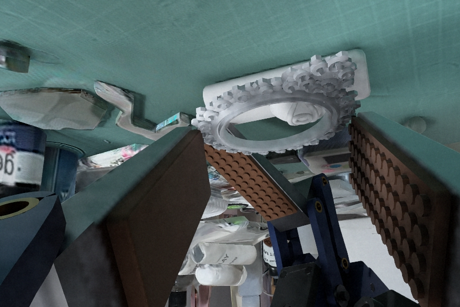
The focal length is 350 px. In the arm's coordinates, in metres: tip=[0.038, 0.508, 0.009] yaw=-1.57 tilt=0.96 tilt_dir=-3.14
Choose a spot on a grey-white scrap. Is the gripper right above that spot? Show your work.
Grey-white scrap: pixel (183, 120)
Where the gripper would land: (266, 17)
Gap right in the image: about -0.047 m
Gap up in the image: about -0.065 m
Image right, in the arm's axes = (cos(yaw), sin(yaw)) = (cos(-1.57), sin(-1.57)) = (0.001, -1.000)
Image up, in the arm's axes = (-sin(yaw), cos(yaw)) = (1.000, 0.001)
Move = gap right * image right + gap up * image up = -0.047 * (0.001, -1.000) + (-0.065) * (1.000, 0.001) = (-0.065, 0.047) m
Target = tip + move = (0.038, 0.508) + (-0.065, 0.047) = (-0.027, 0.555) m
Distance to move = sqrt((-0.065)^2 + 0.047^2) = 0.080 m
Lined up (within 0.02 m)? 0.080 >= 0.02, so no
